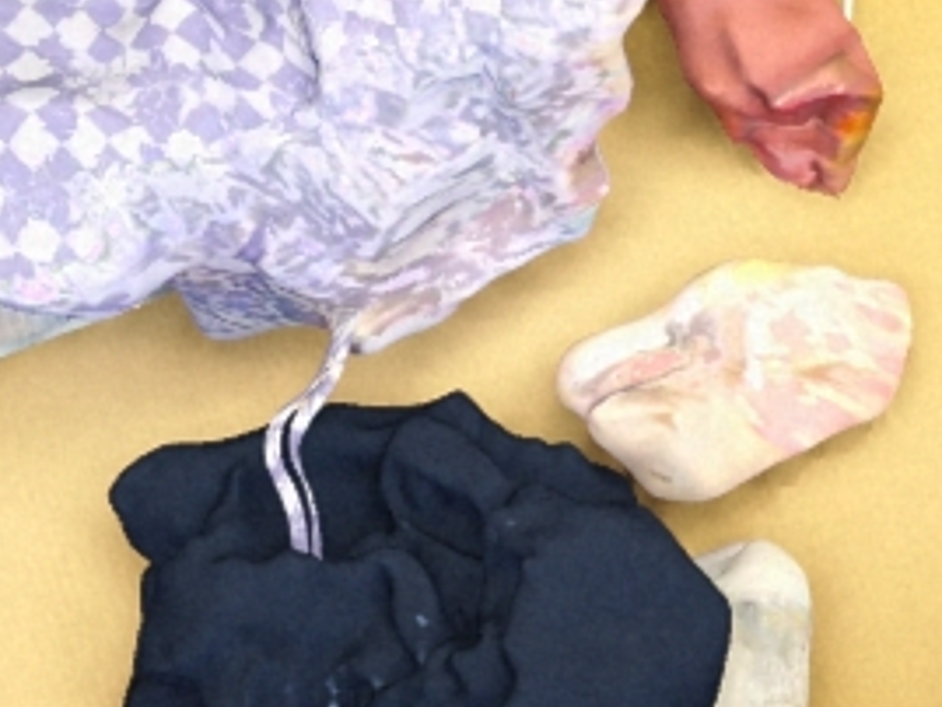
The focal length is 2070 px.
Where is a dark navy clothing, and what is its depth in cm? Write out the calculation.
Pixel: (478, 656)
Edge pixels: (133, 662), (728, 600)
Apparent span = sqrt((728 - 133)^2 + (662 - 600)^2) = 598 px
True span: about 25.3 cm
Distance from the camera = focal length * true span / apparent span = 2070 * 25.3 / 598 = 87.6 cm
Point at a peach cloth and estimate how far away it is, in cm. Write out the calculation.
Pixel: (782, 355)
Edge pixels: (696, 276), (789, 458)
Apparent span = sqrt((789 - 696)^2 + (458 - 276)^2) = 204 px
True span: about 9.5 cm
Distance from the camera = focal length * true span / apparent span = 2070 * 9.5 / 204 = 96.4 cm
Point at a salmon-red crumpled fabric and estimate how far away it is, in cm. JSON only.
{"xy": [716, 15], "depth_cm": 99.4}
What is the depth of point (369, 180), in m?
0.869
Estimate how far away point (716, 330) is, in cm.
97.0
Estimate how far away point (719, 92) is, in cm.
99.4
